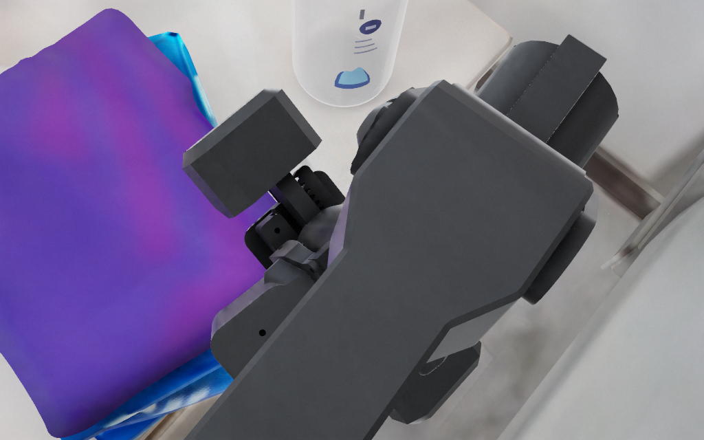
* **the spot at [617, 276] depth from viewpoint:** 44 inches
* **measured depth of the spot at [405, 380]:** 9 inches
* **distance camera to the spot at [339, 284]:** 9 inches
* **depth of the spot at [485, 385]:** 42 inches
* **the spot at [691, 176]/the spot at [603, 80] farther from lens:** the spot at [691, 176]
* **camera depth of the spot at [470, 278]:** 10 inches
